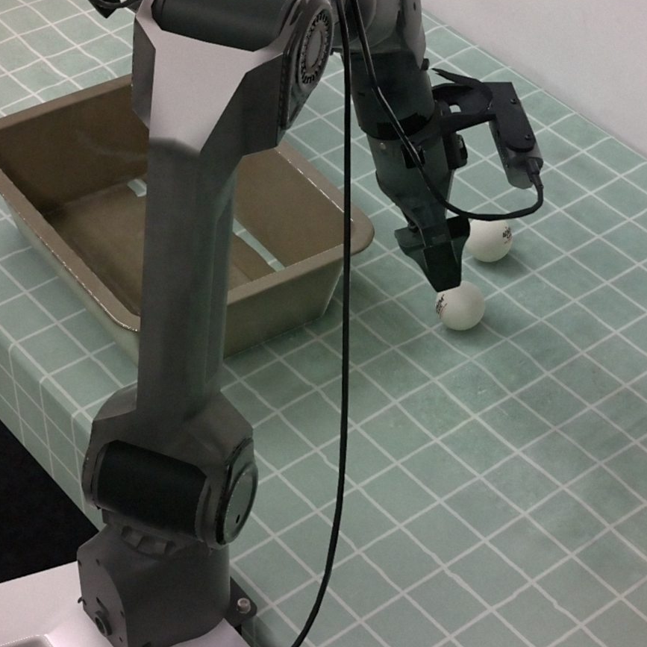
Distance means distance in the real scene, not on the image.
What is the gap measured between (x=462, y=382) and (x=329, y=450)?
0.128m

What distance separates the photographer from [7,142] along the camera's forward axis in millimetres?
1420

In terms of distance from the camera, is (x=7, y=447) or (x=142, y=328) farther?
(x=7, y=447)

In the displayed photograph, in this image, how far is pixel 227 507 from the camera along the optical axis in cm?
100.7

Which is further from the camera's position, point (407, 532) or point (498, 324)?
point (498, 324)

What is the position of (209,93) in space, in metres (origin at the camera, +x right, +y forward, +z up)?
(-0.061, 0.899, 0.123)

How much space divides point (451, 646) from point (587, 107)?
65.2 centimetres

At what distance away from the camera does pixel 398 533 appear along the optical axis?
121.4 centimetres

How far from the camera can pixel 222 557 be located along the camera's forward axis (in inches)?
42.16

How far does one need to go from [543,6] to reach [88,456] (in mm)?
775

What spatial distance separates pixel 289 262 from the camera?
55.86 inches

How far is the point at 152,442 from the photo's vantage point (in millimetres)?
1005

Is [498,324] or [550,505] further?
[498,324]

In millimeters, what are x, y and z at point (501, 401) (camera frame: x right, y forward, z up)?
(139, 1317, -61)

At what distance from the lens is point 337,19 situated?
1.053 metres

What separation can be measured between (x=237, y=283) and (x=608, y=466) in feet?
1.140

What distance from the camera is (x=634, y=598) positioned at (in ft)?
3.862
